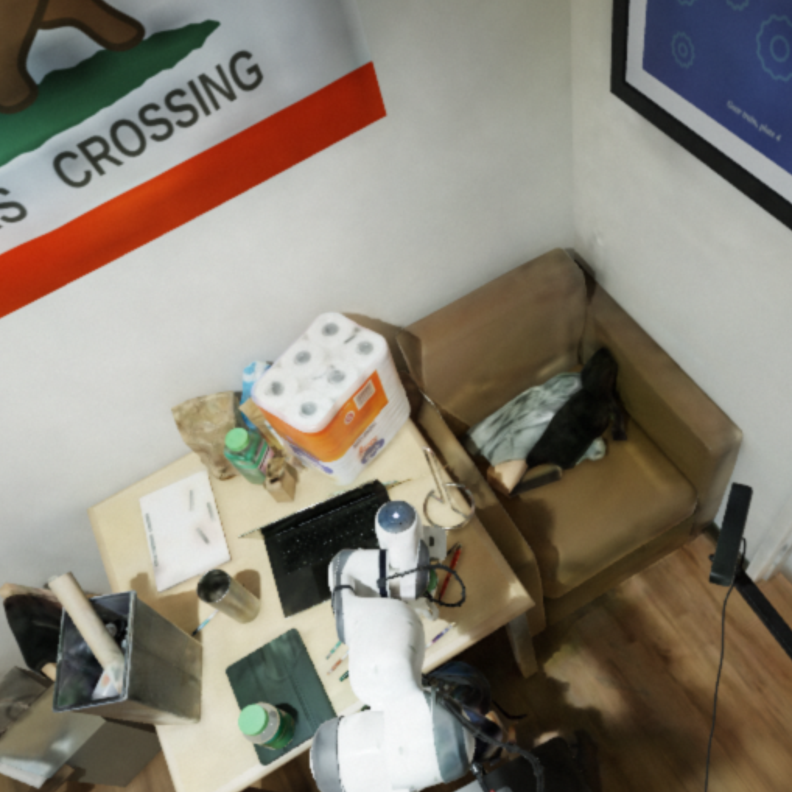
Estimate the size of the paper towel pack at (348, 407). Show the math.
True size ≈ 36.6 cm
Opposite edges: (286, 348), (387, 443)
Apparent size = √((387 - 286)² + (443 - 348)²) = 139 px
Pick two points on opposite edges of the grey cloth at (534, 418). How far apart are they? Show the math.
True size ≈ 39.8 cm
Opposite edges: (474, 458), (581, 387)
Apparent size = √((581 - 474)² + (458 - 387)²) = 128 px
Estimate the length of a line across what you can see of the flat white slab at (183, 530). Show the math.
True size ≈ 20.1 cm
Opposite edges: (148, 540), (220, 521)
Apparent size = √((220 - 148)² + (540 - 521)²) = 74 px
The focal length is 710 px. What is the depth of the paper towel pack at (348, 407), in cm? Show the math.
Depth = focal length × true size / apparent size = 710 × 36.6 / 139 = 186.9 cm
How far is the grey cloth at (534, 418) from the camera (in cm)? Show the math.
Depth = focal length × true size / apparent size = 710 × 39.8 / 128 = 220.8 cm
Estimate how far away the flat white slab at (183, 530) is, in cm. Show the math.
Depth = focal length × true size / apparent size = 710 × 20.1 / 74 = 192.9 cm
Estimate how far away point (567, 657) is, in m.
2.359
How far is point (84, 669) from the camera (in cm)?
146.4
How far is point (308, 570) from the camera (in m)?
1.792
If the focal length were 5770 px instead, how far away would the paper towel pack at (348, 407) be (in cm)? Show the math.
Depth = focal length × true size / apparent size = 5770 × 36.6 / 139 = 1519.3 cm
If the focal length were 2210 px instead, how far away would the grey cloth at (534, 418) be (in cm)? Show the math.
Depth = focal length × true size / apparent size = 2210 × 39.8 / 128 = 687.2 cm
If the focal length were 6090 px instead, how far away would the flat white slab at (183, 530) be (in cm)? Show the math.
Depth = focal length × true size / apparent size = 6090 × 20.1 / 74 = 1654.2 cm
